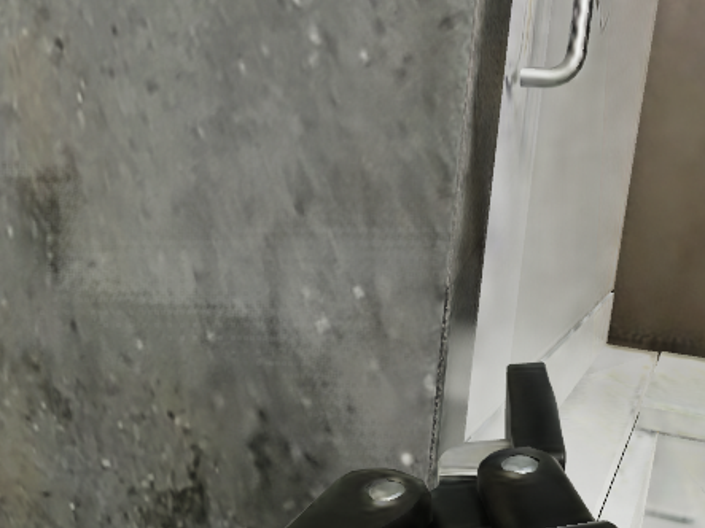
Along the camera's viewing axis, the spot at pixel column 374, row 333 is 28 centimeters out.
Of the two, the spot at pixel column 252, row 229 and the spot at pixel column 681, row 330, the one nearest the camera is the spot at pixel column 252, row 229.
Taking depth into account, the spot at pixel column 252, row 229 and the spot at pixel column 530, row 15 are 19 centimeters apart.
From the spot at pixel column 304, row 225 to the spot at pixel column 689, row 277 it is 87 centimeters.
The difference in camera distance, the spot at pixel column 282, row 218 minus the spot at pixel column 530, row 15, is -13 centimeters.
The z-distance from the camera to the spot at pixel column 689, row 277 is 106 centimeters.
